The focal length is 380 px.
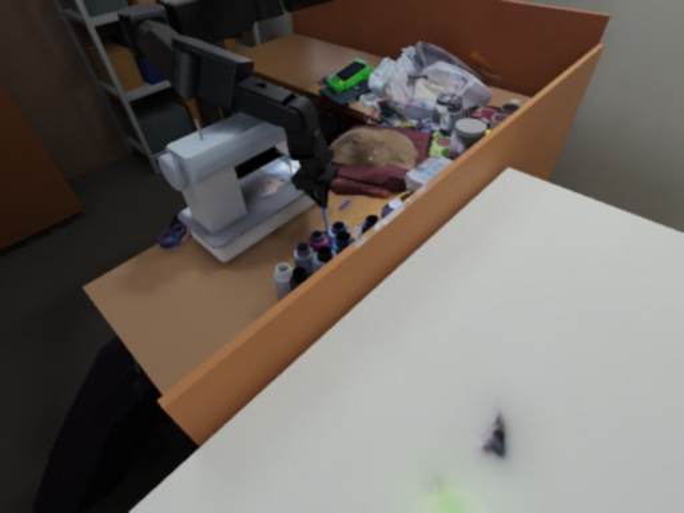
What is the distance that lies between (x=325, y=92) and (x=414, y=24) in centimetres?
52.4

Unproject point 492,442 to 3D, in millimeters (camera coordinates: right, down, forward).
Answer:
(230, 285, 580)

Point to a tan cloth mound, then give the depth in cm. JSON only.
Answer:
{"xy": [397, 146], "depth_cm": 116.7}

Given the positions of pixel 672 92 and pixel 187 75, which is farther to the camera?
pixel 672 92

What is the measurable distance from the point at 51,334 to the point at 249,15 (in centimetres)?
158.3

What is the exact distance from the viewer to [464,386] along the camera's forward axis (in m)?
0.643

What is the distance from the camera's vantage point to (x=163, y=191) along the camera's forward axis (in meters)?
2.419

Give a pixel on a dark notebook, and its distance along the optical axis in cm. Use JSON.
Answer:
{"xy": [341, 100], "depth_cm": 150.8}

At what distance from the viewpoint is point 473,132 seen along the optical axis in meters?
0.959

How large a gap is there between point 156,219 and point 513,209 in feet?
6.509

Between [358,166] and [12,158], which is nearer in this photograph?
[358,166]

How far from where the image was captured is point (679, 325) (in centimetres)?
70.5

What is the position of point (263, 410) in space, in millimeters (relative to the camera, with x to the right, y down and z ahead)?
(-130, 257, 630)

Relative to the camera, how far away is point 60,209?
2153 mm

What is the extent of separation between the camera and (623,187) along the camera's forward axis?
1825 millimetres

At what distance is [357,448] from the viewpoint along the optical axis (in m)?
0.583

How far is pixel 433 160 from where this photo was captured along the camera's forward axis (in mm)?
1004

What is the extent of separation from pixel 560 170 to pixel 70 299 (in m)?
2.553

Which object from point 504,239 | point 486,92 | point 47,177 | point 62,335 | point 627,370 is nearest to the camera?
point 627,370

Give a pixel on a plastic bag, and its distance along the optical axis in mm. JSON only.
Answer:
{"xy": [402, 88], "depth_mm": 1317}
